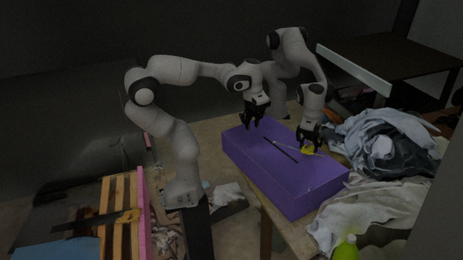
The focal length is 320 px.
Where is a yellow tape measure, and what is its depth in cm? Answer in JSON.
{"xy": [310, 150], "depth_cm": 156.0}
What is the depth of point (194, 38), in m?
3.032
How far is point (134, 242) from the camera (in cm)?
187.0
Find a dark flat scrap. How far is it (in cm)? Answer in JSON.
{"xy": [234, 209], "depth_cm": 241.4}
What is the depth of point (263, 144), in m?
1.708
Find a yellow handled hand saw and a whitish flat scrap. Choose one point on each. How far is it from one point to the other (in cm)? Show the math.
Yellow handled hand saw: pixel (117, 216), depth: about 202.0 cm
Whitish flat scrap: pixel (230, 193), depth: about 257.8 cm
Gap across the image: about 71.1 cm
Depth gap = 257.8 - 202.0 = 55.8 cm
Distance = sqrt(gap across the image^2 + depth gap^2) = sqrt(71.1^2 + 55.8^2) = 90.4 cm
